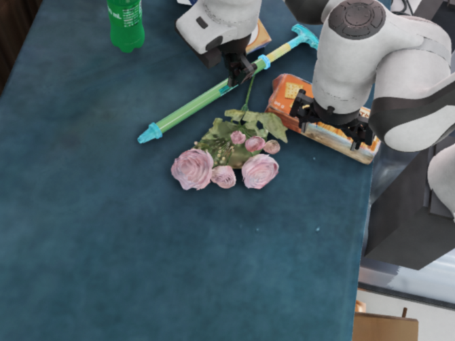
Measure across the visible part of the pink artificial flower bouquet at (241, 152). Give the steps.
True span ≈ 14.8 cm
Edges: (213, 126), (270, 179)
Span in pixels = sqrt((270 - 213)^2 + (179 - 126)^2) = 78 px
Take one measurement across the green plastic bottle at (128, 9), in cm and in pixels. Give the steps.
True span ≈ 6.0 cm
Edges: (108, 11), (141, 9)
Span in pixels = sqrt((141 - 108)^2 + (11 - 9)^2) = 33 px
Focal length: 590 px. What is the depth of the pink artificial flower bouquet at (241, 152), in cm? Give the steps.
Depth = focal length * true span / span in pixels = 590 * 14.8 / 78 = 111.9 cm
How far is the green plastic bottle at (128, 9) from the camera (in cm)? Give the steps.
Depth = focal length * true span / span in pixels = 590 * 6.0 / 33 = 107.3 cm
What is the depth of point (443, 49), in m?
0.765
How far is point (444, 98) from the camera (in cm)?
68.2
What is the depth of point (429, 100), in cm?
69.7
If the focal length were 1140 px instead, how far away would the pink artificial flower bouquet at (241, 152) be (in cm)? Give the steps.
Depth = focal length * true span / span in pixels = 1140 * 14.8 / 78 = 216.3 cm
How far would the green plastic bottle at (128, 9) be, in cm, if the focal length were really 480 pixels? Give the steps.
Depth = focal length * true span / span in pixels = 480 * 6.0 / 33 = 87.3 cm
